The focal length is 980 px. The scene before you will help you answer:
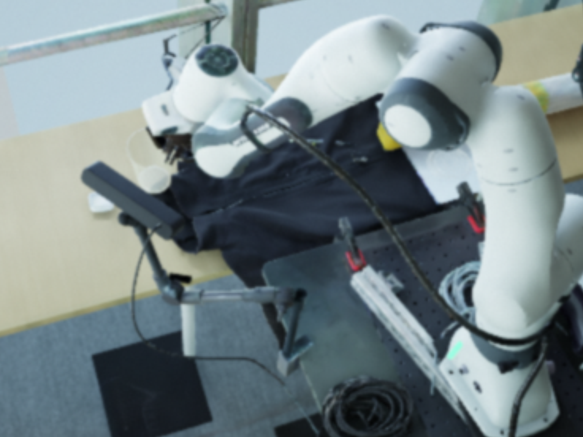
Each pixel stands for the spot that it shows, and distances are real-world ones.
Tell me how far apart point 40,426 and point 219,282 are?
2.057 ft

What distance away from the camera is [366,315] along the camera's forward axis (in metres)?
1.861

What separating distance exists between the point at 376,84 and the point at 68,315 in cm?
87.4

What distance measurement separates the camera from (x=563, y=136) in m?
2.237

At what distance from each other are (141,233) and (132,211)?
0.206 ft

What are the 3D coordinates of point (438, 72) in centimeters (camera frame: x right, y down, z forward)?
(19.1, -19.1, 129.3)

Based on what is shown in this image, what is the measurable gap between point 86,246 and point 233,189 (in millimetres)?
330

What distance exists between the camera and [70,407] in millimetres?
2533

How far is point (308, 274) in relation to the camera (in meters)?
1.900

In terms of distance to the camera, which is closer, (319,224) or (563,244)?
(563,244)

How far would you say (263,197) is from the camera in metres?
2.063

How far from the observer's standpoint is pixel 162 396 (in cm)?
256.5

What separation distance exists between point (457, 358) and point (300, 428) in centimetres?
82.0

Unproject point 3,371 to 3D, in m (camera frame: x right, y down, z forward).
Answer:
(-0.765, 0.407, 2.571)

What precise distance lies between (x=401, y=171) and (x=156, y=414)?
3.084ft

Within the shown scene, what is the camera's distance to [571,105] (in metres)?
2.246

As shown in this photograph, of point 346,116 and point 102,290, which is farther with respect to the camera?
point 346,116

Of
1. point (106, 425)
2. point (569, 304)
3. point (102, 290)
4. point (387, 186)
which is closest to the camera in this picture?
point (569, 304)

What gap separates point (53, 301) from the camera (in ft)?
6.312

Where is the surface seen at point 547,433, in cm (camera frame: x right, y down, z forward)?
(43.5, 36.5, 170.0)

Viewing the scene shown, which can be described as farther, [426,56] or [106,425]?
[106,425]

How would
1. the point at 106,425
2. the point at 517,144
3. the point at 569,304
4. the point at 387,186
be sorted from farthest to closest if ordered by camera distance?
1. the point at 106,425
2. the point at 387,186
3. the point at 569,304
4. the point at 517,144

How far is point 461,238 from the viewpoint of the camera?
196.2 cm
